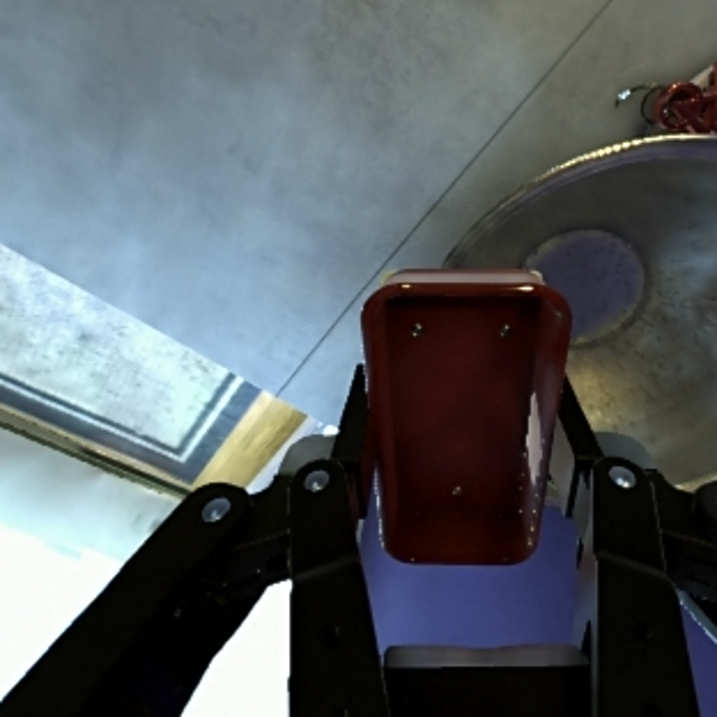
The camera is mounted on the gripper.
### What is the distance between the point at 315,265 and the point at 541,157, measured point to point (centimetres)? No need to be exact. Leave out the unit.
14

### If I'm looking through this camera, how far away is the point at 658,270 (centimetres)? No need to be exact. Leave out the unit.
20

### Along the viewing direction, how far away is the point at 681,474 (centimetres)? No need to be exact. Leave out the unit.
20

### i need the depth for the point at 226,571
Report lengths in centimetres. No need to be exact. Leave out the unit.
9

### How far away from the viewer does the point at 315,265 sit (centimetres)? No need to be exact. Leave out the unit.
24

